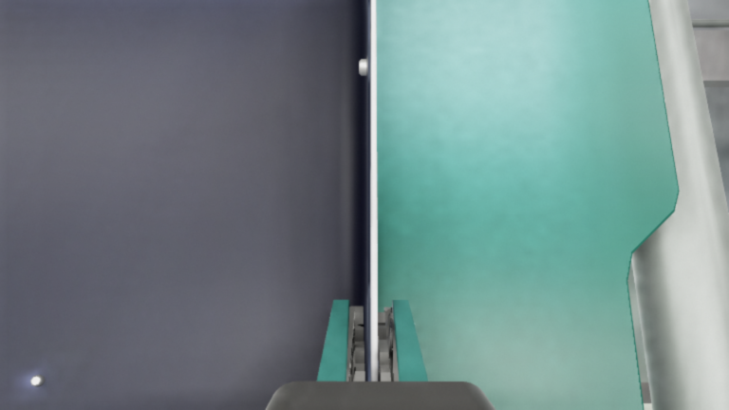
what depth is the point at <287, 43> at
I need it in centimetres. Answer: Approx. 20 centimetres
So how far away from us is the point at <156, 94> in this picture (centimetres)? Answer: Approx. 20 centimetres
Please report the distance between the lens and the point at <564, 232>. I need it in centimetres. Answer: Approx. 22 centimetres
